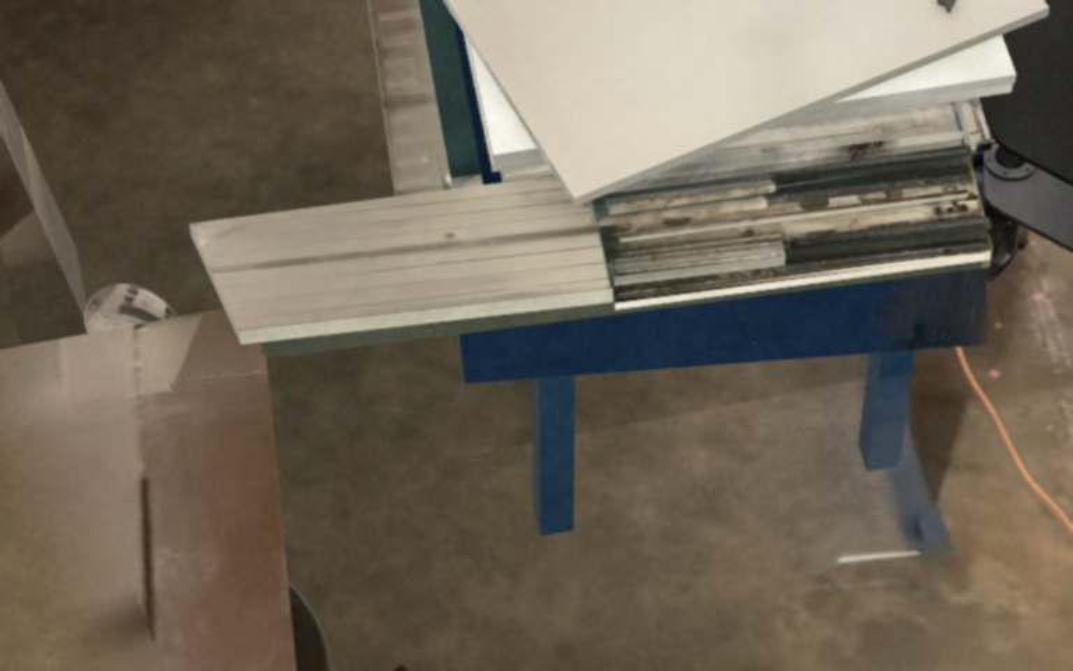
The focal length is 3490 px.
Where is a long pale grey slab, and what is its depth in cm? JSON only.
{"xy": [488, 257], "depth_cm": 445.4}
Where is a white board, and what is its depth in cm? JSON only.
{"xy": [981, 59], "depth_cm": 462.3}
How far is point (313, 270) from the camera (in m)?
4.445
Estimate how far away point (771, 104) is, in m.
4.553
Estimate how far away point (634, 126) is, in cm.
453.1
